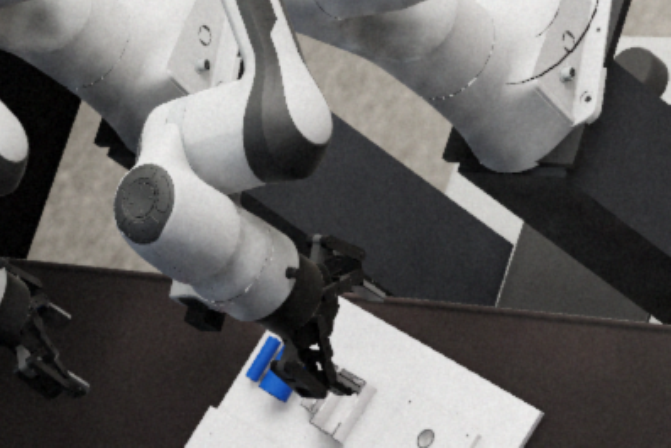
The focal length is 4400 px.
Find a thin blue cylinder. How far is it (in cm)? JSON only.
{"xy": [271, 342], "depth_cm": 456.5}
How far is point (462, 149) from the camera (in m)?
4.528
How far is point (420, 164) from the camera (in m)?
5.656
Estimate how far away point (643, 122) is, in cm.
453.1
